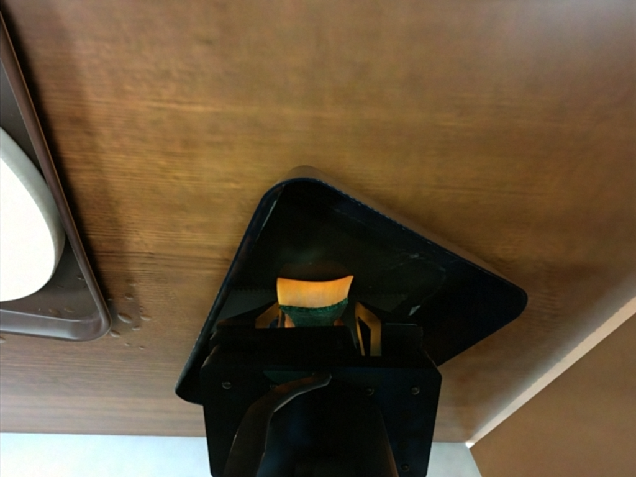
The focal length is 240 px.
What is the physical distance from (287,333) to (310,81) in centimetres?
12.9

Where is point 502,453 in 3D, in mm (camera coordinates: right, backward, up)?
(272, -362, -318)

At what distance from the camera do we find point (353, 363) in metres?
0.103

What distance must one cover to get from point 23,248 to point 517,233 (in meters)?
0.367

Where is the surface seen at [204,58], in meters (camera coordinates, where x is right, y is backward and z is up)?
(-0.057, -0.122, 0.090)

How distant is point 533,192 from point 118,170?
0.886ft

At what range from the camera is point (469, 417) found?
1.225ft

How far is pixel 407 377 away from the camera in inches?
4.01

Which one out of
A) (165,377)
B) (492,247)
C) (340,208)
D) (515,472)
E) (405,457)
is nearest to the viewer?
(405,457)

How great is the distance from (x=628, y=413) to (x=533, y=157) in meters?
0.271

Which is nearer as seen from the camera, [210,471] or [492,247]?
[210,471]

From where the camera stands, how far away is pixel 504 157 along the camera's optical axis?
150mm

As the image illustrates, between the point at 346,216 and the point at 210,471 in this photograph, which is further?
the point at 346,216

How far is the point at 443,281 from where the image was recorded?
7.89 inches

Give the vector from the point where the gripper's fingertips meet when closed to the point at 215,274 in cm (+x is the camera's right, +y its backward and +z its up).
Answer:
(-8.7, -0.1, 2.7)

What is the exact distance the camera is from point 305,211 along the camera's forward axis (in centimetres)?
16.4

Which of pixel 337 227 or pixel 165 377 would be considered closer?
pixel 337 227

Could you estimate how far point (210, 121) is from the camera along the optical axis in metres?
0.139

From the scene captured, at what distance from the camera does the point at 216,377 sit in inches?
4.01

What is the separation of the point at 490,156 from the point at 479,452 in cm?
50.6

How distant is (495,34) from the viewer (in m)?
0.117

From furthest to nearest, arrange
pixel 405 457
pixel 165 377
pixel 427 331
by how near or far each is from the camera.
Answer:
1. pixel 165 377
2. pixel 427 331
3. pixel 405 457

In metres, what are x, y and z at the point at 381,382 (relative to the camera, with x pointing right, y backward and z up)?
(0.027, -0.102, -0.060)

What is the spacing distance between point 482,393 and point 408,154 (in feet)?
1.164

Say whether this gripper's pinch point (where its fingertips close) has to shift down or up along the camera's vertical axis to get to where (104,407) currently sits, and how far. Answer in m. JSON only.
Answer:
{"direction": "down", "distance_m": 0.190}

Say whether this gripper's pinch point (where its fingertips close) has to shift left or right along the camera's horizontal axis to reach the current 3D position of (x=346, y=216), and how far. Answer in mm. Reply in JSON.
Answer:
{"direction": "right", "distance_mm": 20}

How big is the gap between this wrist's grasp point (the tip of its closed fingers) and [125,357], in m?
0.246
